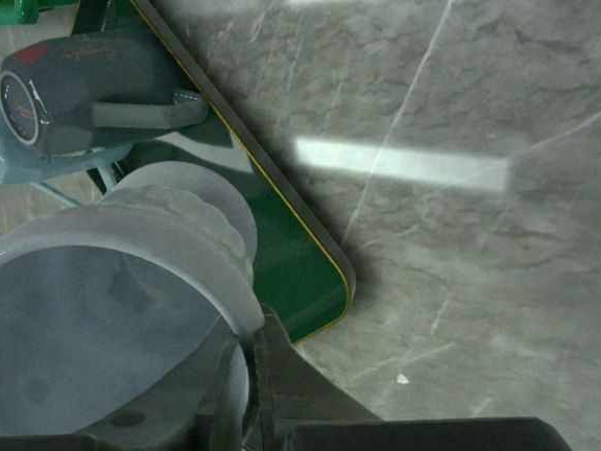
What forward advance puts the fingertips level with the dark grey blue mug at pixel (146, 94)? 20.5 cm
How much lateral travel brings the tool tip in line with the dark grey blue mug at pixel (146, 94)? left 7.2 cm
